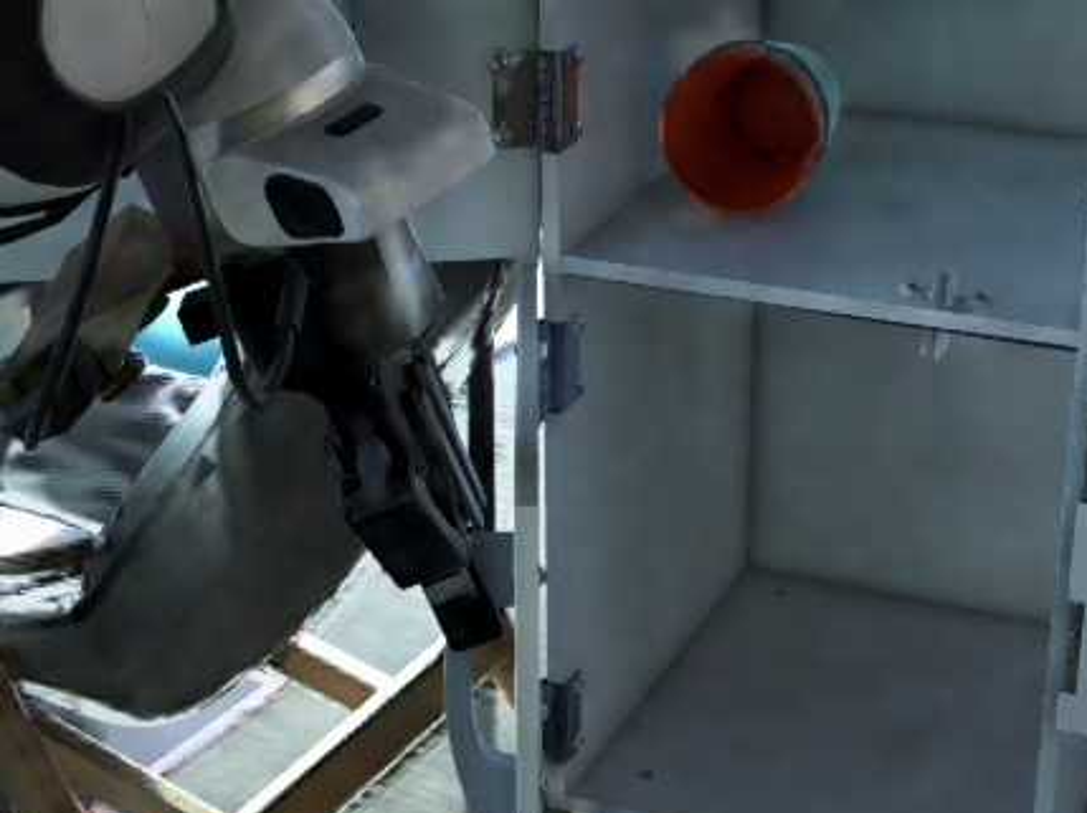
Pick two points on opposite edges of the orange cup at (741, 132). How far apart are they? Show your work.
Physical span ~ 8.1 cm
Edge pixels: (741, 50), (741, 215)
Span in pixels = 215 - 50 = 165 px
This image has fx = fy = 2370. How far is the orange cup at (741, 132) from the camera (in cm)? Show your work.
Depth = focal length * physical span / span in pixels = 2370 * 8.1 / 165 = 116.3 cm
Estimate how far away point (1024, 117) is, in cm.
125.0
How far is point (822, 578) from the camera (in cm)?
141.0
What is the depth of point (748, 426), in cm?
138.6
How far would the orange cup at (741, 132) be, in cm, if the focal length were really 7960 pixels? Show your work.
Depth = focal length * physical span / span in pixels = 7960 * 8.1 / 165 = 390.8 cm
